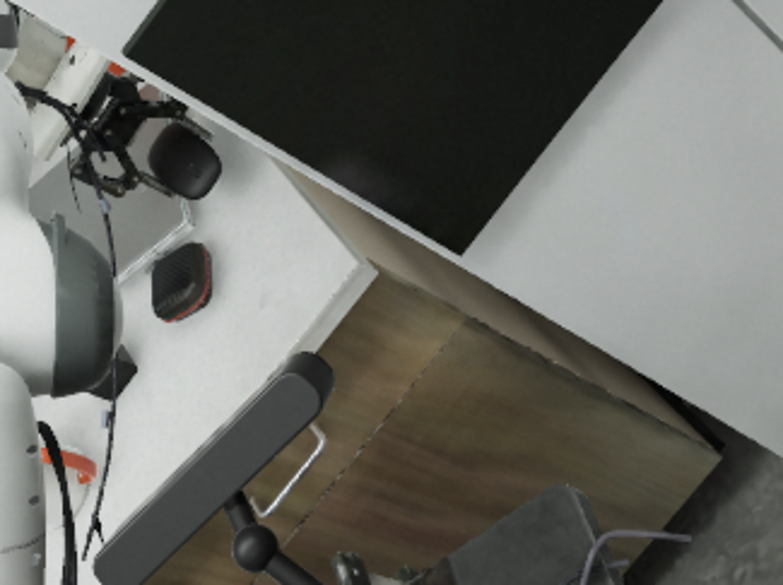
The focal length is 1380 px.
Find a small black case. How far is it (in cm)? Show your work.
Pixel: (191, 270)
Edges: (183, 243), (183, 319)
Size in the image = 319 - 243 = 76 px
Real size: about 7.8 cm
Distance = focal length * real size / size in the image = 1380 * 7.8 / 76 = 141.6 cm
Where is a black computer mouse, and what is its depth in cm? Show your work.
Pixel: (196, 157)
Edges: (163, 182), (204, 142)
Size in the image = sqrt((204 - 163)^2 + (182 - 142)^2) = 57 px
Real size: about 6.0 cm
Distance = focal length * real size / size in the image = 1380 * 6.0 / 57 = 145.3 cm
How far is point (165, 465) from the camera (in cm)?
133.6
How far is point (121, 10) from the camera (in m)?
0.860
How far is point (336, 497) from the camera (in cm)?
145.6
